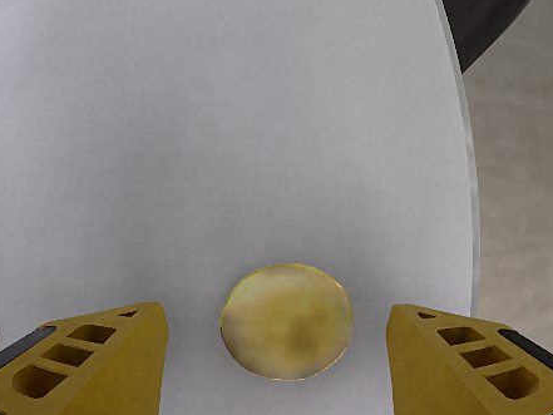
Q1. Tell me if point (523, 369) is farther away than the yellow disc near (284, 305). Write 1 for yes and 0 for no.
A1. 0

Q2. Tell me if point (270, 337) is farther away than point (406, 344). Write 1 for yes and 0 for no.
A2. 1

Q3. Tell me if point (284, 354) is farther away than point (448, 331). Write 1 for yes and 0 for no.
A3. 1

